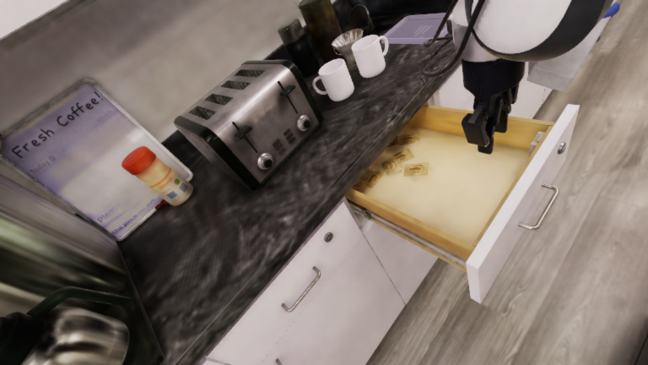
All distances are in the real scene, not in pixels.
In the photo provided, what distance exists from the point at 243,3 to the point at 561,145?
0.972m

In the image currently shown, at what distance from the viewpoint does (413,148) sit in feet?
2.531

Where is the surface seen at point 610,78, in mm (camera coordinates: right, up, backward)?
(1571, 567, -1500)

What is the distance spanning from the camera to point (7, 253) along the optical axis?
1.507 feet

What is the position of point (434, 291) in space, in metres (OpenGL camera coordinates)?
(0.478, -0.467, -1.178)

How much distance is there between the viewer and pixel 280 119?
0.649 metres

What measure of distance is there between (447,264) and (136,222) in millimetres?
1208

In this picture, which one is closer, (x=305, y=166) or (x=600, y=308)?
(x=305, y=166)

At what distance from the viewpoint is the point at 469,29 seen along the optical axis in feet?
0.738

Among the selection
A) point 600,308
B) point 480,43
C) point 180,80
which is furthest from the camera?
point 600,308

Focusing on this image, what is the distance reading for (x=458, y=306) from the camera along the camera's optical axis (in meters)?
1.106

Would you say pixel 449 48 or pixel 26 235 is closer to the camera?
pixel 26 235

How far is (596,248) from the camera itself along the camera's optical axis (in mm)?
1042

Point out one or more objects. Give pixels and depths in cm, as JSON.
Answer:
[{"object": "white mug", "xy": [339, 78], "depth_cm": 73.7}, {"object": "drawer", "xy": [485, 228], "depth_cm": 46.8}, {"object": "base cabinet door", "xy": [346, 316], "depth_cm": 80.1}, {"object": "metal pot", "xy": [50, 336], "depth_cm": 40.9}]

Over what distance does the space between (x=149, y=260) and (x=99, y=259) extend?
100mm

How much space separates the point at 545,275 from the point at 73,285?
1.447 meters

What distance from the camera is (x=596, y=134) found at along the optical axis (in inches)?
52.39

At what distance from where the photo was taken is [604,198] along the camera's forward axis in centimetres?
113.9
